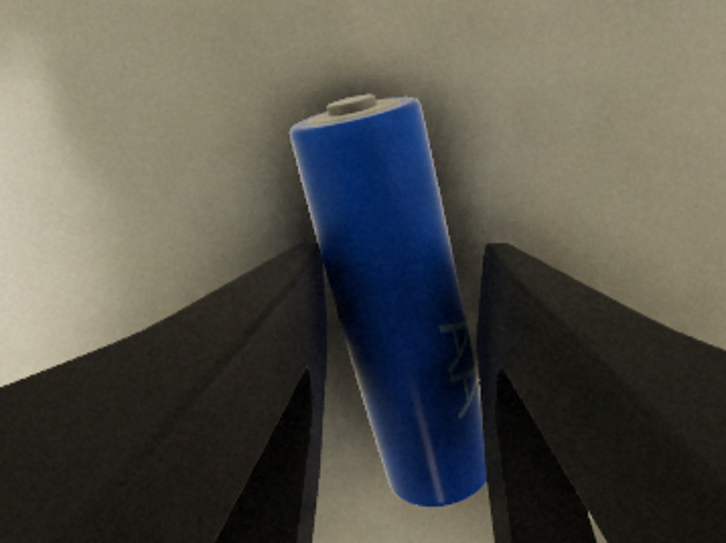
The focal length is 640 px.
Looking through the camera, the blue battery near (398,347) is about 2.6 in away.
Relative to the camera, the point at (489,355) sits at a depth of 2.6 in.
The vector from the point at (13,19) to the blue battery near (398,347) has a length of 2.5 in.
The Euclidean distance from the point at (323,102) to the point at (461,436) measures 1.7 in.
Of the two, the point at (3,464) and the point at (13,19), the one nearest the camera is the point at (3,464).
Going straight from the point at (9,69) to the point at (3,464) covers 2.8 in.
